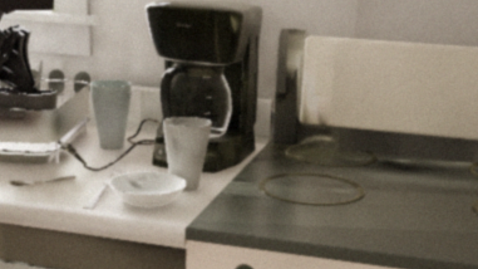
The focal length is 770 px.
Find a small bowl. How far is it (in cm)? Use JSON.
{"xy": [142, 184], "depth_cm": 141.1}
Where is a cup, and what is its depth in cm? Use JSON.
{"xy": [180, 151], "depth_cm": 138.7}
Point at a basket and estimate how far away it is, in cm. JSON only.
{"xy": [0, 106], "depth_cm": 149.2}
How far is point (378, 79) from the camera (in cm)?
165.7
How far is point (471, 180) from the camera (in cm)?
154.3
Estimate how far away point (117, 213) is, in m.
1.30
